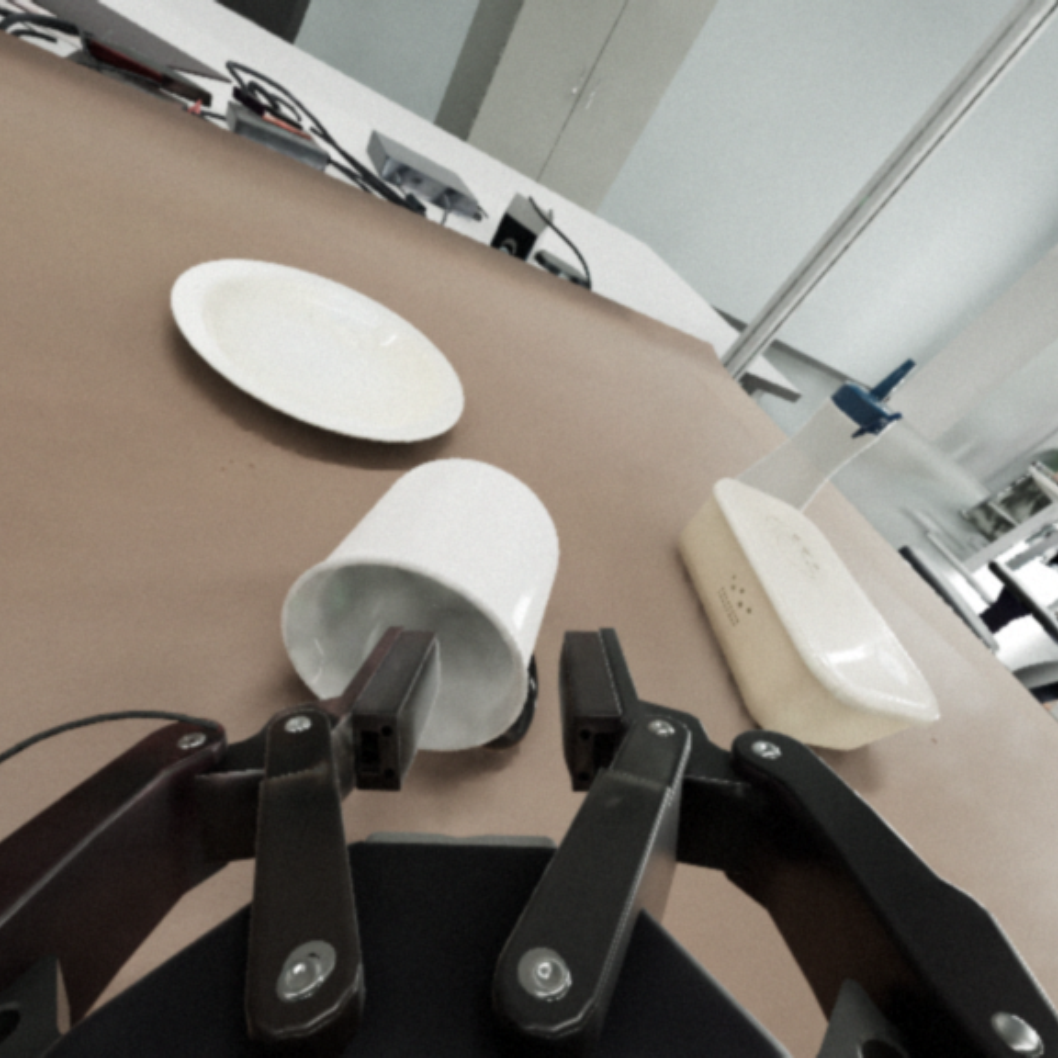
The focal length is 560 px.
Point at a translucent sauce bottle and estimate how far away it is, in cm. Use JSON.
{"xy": [787, 469], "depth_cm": 52.3}
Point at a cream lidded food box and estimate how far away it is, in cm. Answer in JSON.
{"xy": [754, 665], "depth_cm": 35.9}
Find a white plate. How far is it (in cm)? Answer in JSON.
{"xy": [326, 348], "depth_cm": 38.8}
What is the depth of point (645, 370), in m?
0.772
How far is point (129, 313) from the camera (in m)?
0.322
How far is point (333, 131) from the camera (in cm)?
83.4
